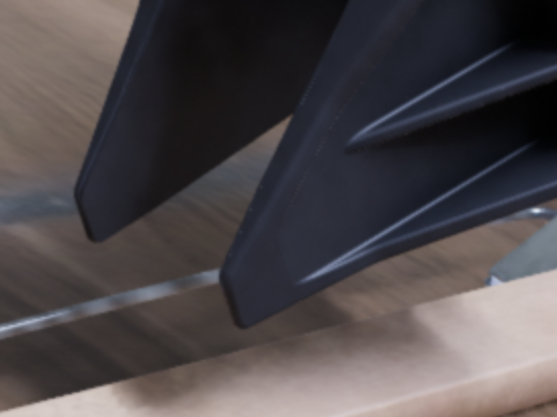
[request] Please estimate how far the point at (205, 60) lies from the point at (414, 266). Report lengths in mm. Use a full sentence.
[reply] The distance of the point at (205, 60) from the point at (414, 266) is about 110 millimetres.
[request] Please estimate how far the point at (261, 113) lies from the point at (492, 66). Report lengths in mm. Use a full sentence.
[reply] The distance of the point at (261, 113) from the point at (492, 66) is about 62 millimetres.
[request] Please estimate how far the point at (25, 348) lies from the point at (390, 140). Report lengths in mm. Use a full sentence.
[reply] The distance of the point at (25, 348) from the point at (390, 140) is about 109 millimetres.
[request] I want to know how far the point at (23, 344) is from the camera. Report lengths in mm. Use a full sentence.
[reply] The camera sees the point at (23, 344) at a depth of 553 millimetres.
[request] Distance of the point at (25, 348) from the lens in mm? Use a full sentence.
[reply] From the viewpoint of this photo, the point at (25, 348) is 551 millimetres away.
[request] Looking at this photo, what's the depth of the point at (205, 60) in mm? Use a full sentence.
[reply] The camera's distance to the point at (205, 60) comes out to 515 millimetres.
